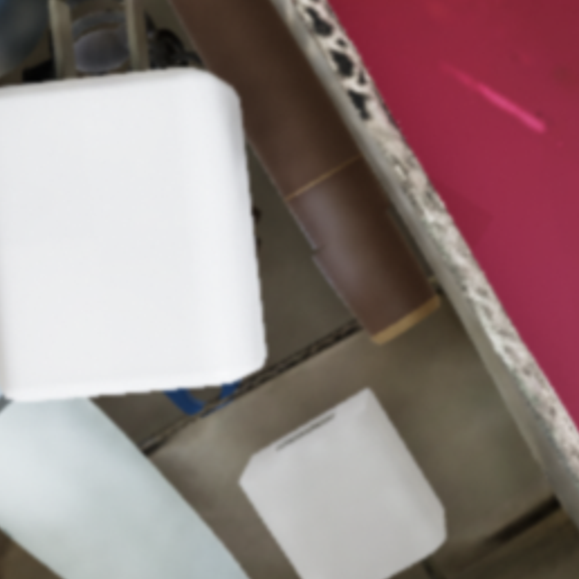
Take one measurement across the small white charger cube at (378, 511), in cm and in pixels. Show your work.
Real span ≈ 2.9 cm
Opposite edges: (292, 565), (426, 482)
Span in the image = √((426 - 292)² + (565 - 482)²) = 158 px
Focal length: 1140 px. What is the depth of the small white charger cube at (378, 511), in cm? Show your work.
Depth = focal length × real span / span in the image = 1140 × 2.9 / 158 = 20.9 cm
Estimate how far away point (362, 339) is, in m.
0.22
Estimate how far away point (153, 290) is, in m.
0.18
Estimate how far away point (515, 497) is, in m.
0.22
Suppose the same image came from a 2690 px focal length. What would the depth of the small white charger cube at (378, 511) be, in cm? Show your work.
Depth = focal length × real span / span in the image = 2690 × 2.9 / 158 = 49.4 cm
